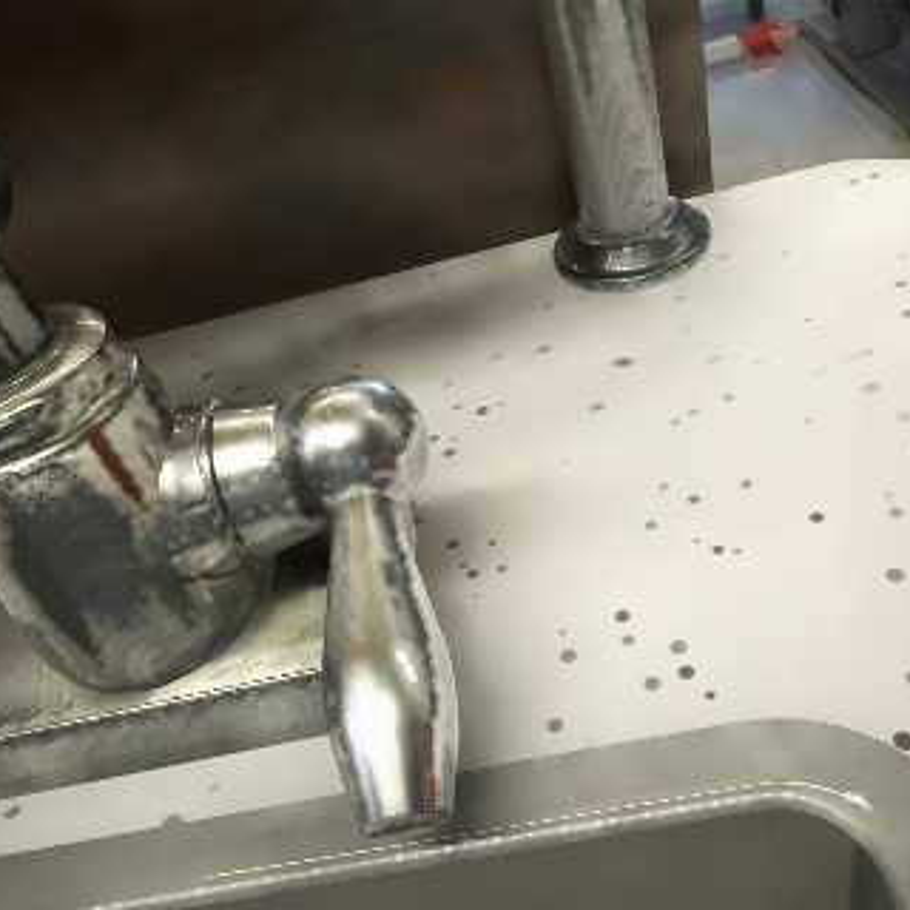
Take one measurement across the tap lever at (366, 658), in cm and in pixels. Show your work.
Physical size ≈ 7.1 cm
Opposite edges: (309, 392), (404, 835)
Size in pixels = √((404 - 309)² + (835 - 392)²) = 453 px
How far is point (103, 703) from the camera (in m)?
0.17
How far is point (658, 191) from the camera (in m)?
0.25
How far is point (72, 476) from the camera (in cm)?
14.3
